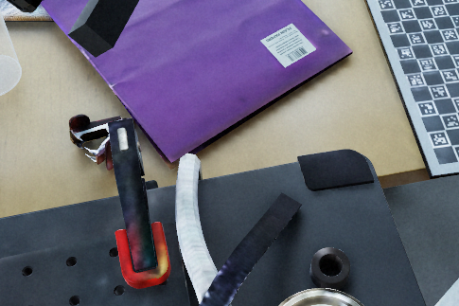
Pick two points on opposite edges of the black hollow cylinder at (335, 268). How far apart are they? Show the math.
True size ≈ 2.4 cm
Edges: (310, 268), (349, 268)
Size in pixels = 349 - 310 = 39 px
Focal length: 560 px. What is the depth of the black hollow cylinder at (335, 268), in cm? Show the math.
Distance from the camera = focal length × true size / size in pixels = 560 × 2.4 / 39 = 34.5 cm
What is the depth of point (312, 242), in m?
0.366
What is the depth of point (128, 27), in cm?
58.3
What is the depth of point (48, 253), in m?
0.338
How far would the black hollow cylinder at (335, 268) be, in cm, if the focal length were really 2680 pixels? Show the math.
Distance from the camera = focal length × true size / size in pixels = 2680 × 2.4 / 39 = 164.9 cm
